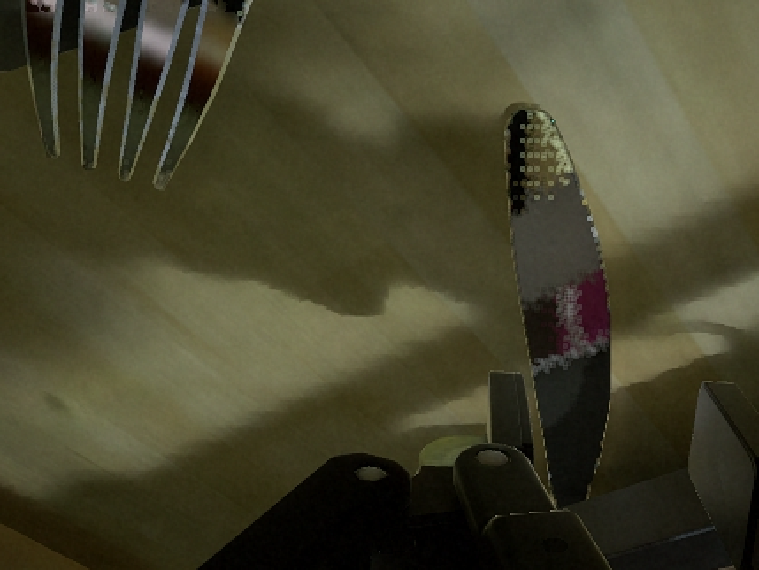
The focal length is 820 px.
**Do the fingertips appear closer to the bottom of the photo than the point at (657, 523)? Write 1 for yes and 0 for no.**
0.

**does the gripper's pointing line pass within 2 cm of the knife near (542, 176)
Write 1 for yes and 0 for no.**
0

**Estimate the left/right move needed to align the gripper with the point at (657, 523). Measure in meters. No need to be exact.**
Right by 0.02 m.

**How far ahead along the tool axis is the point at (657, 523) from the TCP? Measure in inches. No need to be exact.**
About 1 in.

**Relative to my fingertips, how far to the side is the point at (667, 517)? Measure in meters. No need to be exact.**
Right by 0.02 m.

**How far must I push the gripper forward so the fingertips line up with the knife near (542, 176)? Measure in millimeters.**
About 19 mm.

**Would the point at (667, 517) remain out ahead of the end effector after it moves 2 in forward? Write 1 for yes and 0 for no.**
0

